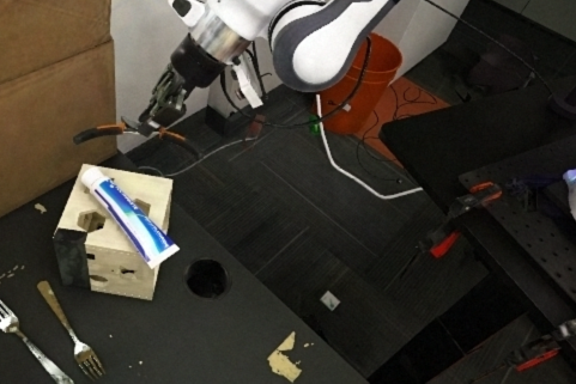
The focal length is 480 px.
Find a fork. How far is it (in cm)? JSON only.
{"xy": [79, 351], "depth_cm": 68.9}
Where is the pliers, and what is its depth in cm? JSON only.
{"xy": [110, 129], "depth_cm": 75.2}
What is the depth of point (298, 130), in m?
2.16
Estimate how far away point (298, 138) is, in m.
2.13
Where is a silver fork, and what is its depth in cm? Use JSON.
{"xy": [13, 322], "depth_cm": 70.3}
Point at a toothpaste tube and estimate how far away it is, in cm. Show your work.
Pixel: (115, 200)
Edges: (100, 177), (166, 259)
Span in the image = √((166 - 100)² + (259 - 177)²) = 105 px
Actual span ≈ 15.1 cm
Distance = focal length × actual span / span in the image = 480 × 15.1 / 105 = 69.0 cm
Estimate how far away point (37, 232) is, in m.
0.81
